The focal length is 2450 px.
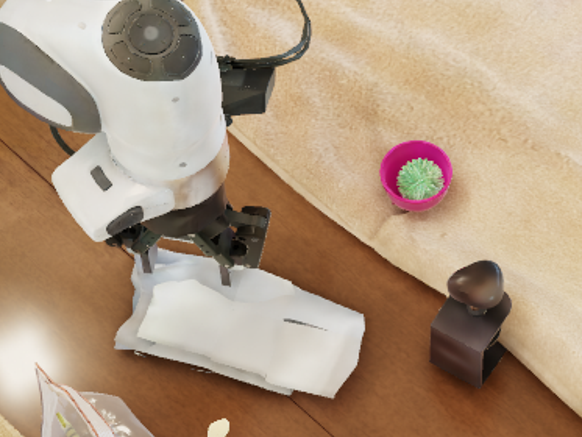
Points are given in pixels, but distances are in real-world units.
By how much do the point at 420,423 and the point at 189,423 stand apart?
0.607ft

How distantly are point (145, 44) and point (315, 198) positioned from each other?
407 mm

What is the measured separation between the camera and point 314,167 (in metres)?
2.068

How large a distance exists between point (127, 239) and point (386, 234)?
219mm

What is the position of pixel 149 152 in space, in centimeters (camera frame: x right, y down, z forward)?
(-10.2, -4.8, 175.2)

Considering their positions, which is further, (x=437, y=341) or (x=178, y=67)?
(x=437, y=341)

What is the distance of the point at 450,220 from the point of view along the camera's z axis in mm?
2036

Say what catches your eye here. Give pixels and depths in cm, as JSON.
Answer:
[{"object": "green spiky ball", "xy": [426, 180], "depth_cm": 202.6}, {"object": "crumpled white sheet", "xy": [189, 326], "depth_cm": 197.7}]

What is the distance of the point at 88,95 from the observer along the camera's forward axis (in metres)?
1.729

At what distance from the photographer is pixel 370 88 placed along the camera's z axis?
82.86 inches

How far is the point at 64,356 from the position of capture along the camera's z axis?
2000 millimetres

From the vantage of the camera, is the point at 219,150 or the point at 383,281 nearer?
the point at 219,150

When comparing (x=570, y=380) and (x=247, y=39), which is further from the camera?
(x=247, y=39)

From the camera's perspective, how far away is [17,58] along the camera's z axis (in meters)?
1.738

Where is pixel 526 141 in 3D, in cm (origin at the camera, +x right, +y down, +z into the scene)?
(19.9, -6.5, 207.5)

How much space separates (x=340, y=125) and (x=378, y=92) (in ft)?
0.145

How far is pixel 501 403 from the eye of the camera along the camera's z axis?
6.446 feet

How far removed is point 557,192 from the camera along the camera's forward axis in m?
2.048
